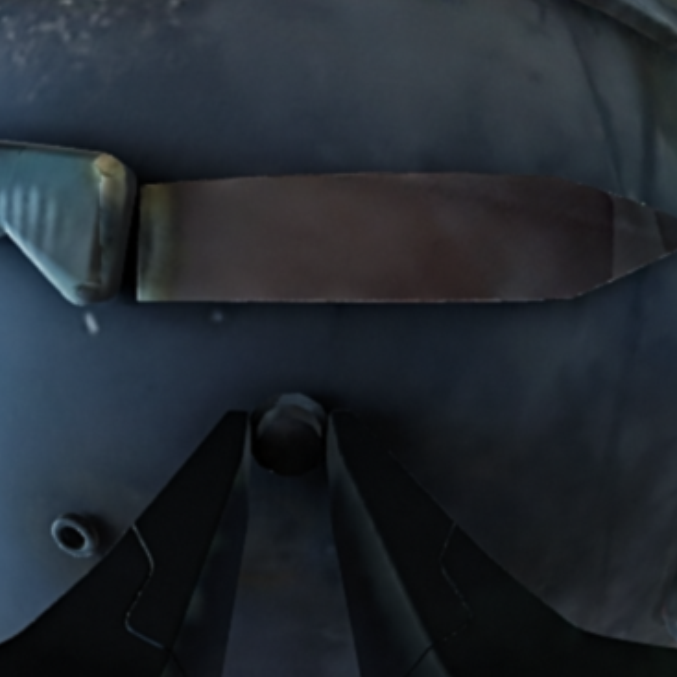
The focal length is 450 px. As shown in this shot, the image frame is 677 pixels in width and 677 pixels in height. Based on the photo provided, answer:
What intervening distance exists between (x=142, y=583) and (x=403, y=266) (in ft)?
0.22

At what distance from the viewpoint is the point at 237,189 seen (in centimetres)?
7.7

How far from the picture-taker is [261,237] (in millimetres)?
79

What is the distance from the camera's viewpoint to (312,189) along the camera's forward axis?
79mm

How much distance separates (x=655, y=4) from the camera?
7.3 cm

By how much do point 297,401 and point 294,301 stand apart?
1.9 centimetres

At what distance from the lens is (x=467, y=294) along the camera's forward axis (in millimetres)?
86

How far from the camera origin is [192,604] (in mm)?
40

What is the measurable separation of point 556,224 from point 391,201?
0.04 meters

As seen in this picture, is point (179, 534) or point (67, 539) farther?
point (67, 539)

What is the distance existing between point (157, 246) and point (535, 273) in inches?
2.98

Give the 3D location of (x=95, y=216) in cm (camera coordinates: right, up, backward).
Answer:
(-3.9, 2.0, -6.3)

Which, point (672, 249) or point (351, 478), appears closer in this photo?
point (351, 478)

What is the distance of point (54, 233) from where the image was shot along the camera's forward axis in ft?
0.20

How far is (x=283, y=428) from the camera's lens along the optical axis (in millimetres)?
76

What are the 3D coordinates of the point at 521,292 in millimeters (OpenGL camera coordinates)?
(38, 9, -87)
